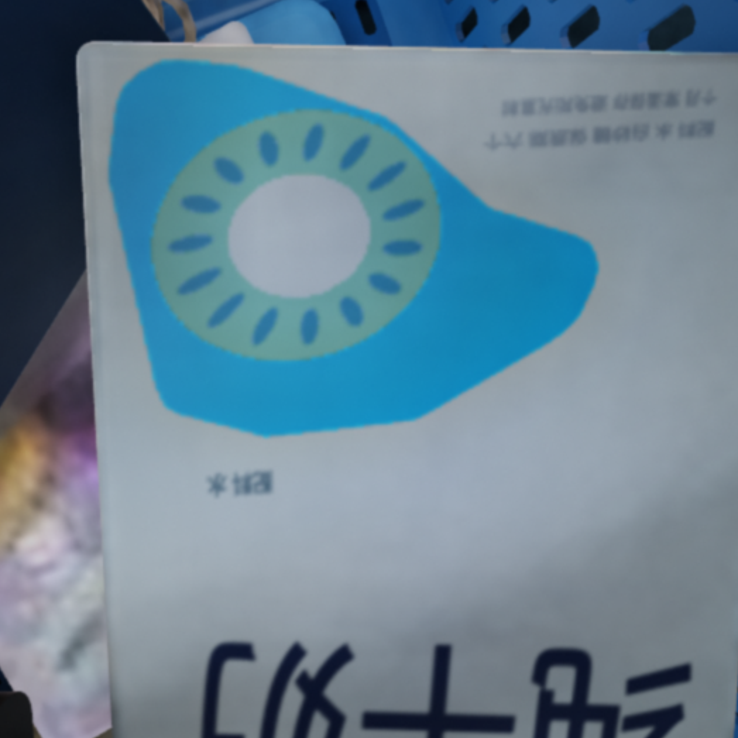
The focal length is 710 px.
From fingertips to the point at (x=48, y=651), what's the distance in cm? Digits only. Answer: 6.1
